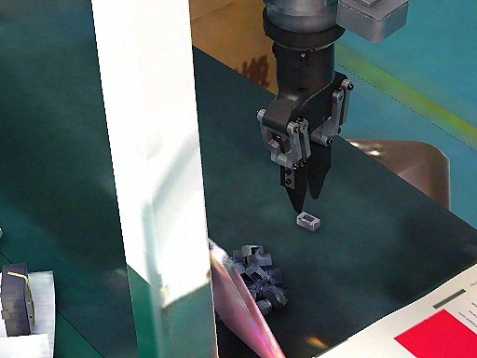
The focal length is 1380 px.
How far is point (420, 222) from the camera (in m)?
1.254
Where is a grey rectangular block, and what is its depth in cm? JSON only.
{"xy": [279, 303], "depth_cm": 116.4}
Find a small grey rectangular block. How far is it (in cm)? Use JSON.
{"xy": [307, 222], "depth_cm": 124.8}
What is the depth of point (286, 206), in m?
1.280
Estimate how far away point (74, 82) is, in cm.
145.8
